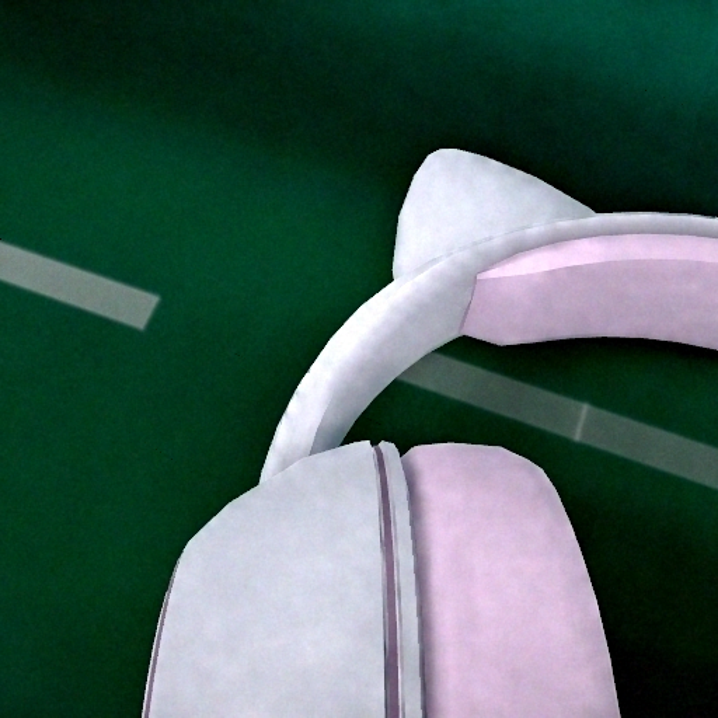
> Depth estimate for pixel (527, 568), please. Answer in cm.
~10.7 centimetres.
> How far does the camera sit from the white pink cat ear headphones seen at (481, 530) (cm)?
~11.1 centimetres.
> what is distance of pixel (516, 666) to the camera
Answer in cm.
~9.8 centimetres.
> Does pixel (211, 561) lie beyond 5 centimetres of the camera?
Yes.
